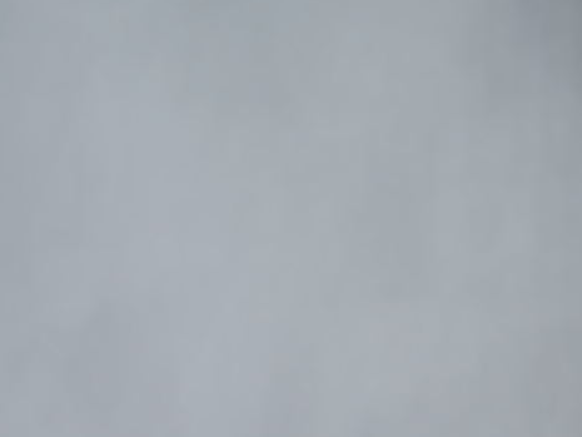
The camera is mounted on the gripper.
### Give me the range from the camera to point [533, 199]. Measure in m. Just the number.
0.268

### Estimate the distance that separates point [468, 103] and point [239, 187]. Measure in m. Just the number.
0.105

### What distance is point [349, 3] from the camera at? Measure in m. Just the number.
0.280

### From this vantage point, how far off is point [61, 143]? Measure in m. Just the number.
0.300

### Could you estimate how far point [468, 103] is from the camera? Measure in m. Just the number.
0.272

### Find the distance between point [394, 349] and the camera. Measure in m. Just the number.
0.277

